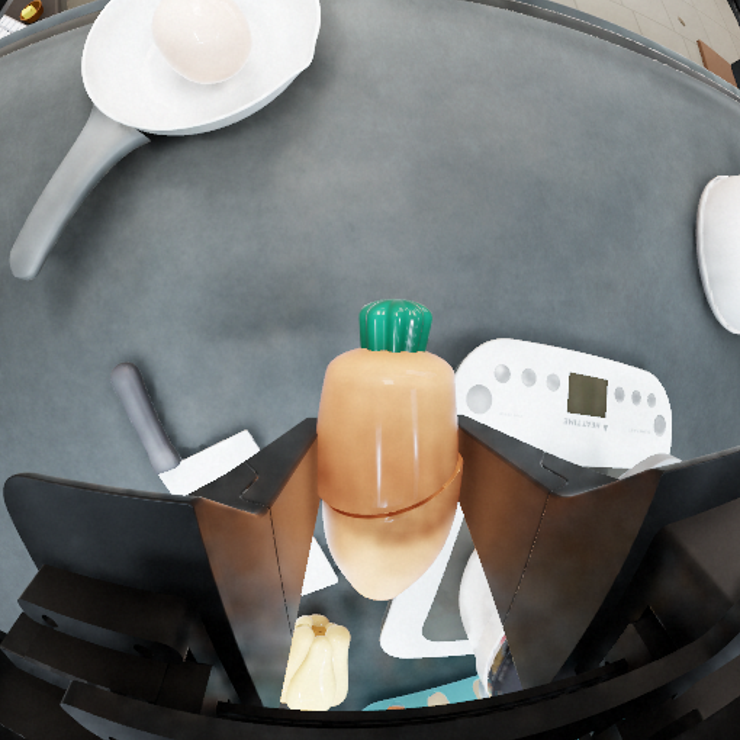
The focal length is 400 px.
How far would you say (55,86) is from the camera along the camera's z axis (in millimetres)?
136

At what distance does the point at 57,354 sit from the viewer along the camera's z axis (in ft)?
0.538

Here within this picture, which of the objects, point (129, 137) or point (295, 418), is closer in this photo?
point (129, 137)

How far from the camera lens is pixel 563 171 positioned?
19.0 centimetres

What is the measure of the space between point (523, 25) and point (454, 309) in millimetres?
190

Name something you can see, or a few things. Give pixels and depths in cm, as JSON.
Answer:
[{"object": "white kettle", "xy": [739, 263], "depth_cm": 18.1}, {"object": "egg", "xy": [187, 34], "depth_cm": 11.2}, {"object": "toy carrot", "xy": [396, 434], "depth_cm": 8.1}]

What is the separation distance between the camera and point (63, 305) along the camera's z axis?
0.161 meters

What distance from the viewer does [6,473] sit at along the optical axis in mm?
167

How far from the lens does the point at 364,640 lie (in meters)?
0.219

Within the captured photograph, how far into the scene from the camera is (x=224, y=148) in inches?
6.38

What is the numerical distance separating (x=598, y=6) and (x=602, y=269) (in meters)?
1.633

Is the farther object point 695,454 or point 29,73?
point 695,454

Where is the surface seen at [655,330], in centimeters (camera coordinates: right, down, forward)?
(18.6, -2.2, 21.7)

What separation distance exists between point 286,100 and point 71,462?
220 millimetres

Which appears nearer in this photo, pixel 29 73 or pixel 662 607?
pixel 662 607

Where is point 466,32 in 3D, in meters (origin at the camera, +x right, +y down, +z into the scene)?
(0.058, -0.190, 0.168)

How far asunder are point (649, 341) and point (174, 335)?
0.275 metres

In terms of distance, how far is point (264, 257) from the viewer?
17.4 cm
